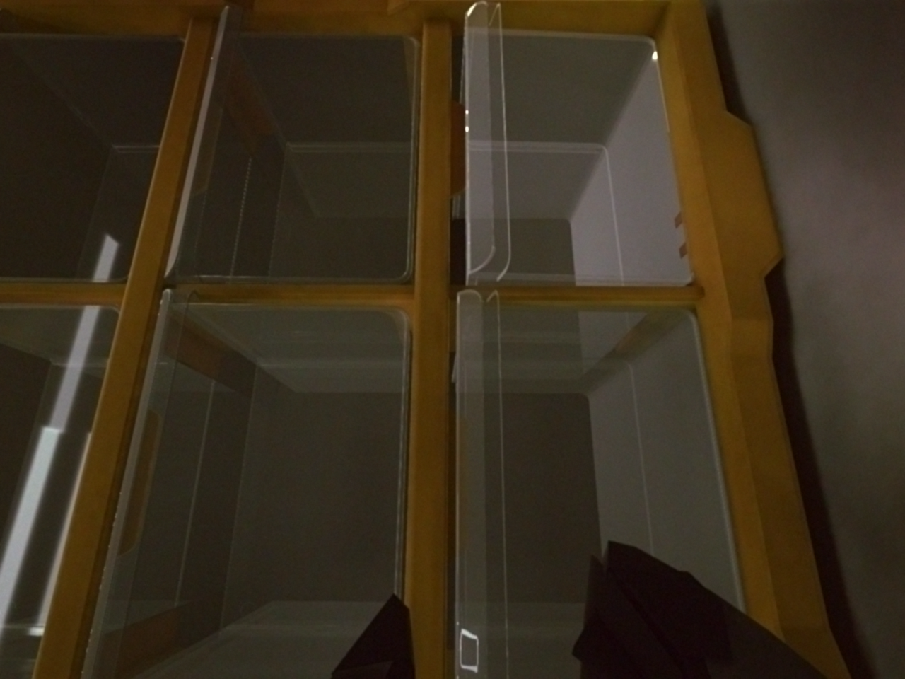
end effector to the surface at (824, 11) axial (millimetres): 66
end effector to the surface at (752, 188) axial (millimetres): 80
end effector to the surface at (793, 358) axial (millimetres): 60
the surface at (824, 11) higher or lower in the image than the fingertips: higher
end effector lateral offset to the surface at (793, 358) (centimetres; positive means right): 9.9
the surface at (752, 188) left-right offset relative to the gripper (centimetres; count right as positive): 9.3
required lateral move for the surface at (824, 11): right
